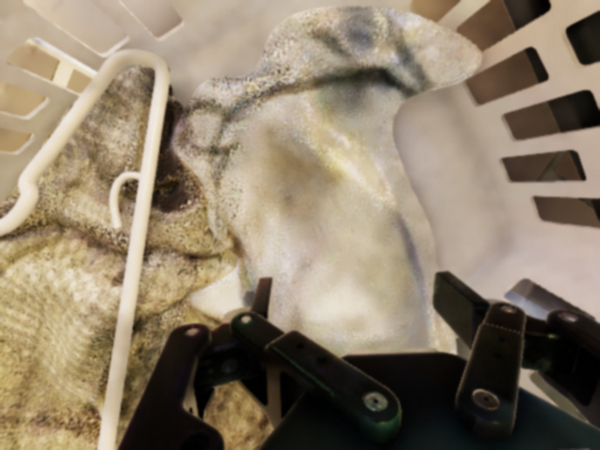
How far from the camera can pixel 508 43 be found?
6.59 inches

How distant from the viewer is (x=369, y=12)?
0.538 feet

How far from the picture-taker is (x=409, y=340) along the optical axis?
176 millimetres

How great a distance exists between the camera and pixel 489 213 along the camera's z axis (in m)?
0.251

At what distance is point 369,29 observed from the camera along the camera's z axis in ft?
0.556

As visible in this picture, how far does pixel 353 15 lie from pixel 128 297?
0.191 metres

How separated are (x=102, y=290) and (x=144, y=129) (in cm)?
10.3

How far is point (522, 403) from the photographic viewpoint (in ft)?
0.251

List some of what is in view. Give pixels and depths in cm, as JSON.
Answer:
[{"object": "white coat hanger", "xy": [113, 387], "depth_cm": 14.9}]

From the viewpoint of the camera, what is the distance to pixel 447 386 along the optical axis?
8.2 centimetres

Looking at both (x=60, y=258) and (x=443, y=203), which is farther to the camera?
(x=443, y=203)

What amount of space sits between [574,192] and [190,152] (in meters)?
0.238

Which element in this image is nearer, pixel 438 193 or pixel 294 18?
pixel 294 18

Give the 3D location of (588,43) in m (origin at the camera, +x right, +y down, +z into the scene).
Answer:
(0.157, -0.098, 0.161)

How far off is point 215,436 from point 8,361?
206mm

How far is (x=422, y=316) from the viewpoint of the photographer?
0.182 m

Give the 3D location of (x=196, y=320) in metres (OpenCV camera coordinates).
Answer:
(-0.066, 0.061, 0.190)

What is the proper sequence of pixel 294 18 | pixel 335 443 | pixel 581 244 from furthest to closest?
pixel 581 244
pixel 294 18
pixel 335 443
